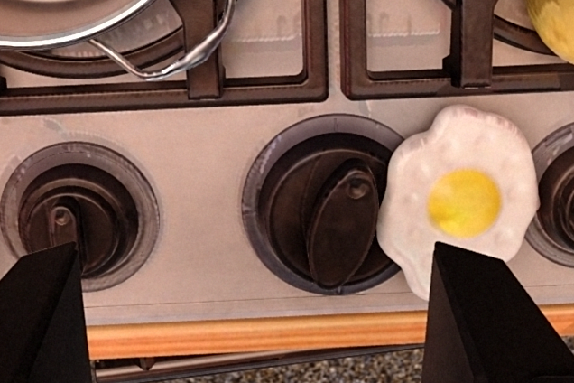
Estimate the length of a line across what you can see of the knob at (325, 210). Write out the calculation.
Actual size ≈ 4.6 cm
Edge pixels: (324, 133), (327, 290)
Size in the image = √((327 − 324)² + (290 − 133)²) = 157 px
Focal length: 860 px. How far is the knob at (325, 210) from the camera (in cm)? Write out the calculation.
Distance = focal length × actual size ÷ size in the image = 860 × 4.6 ÷ 157 = 25.2 cm
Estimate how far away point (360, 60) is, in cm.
24.5
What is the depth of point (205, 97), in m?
0.238
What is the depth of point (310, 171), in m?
0.252
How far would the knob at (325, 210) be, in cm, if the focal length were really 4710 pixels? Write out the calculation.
Distance = focal length × actual size ÷ size in the image = 4710 × 4.6 ÷ 157 = 138.0 cm
